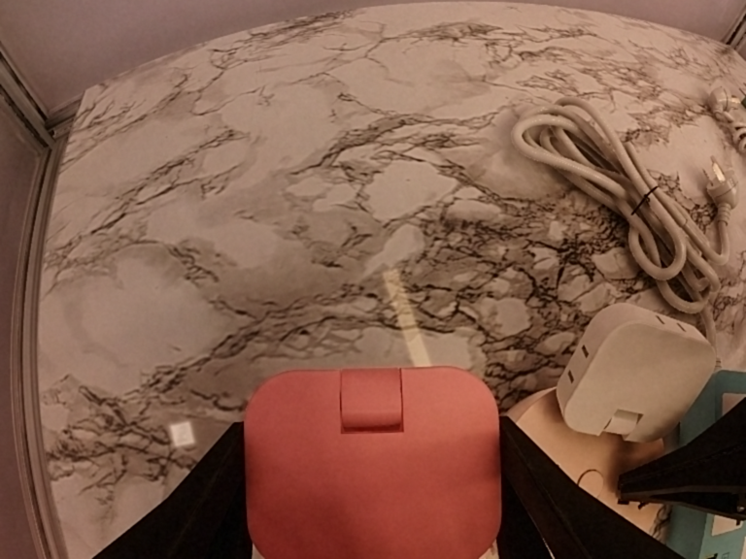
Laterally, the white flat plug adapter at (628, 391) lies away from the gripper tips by 103 mm to the right.
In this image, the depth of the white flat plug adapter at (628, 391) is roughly 123 mm.
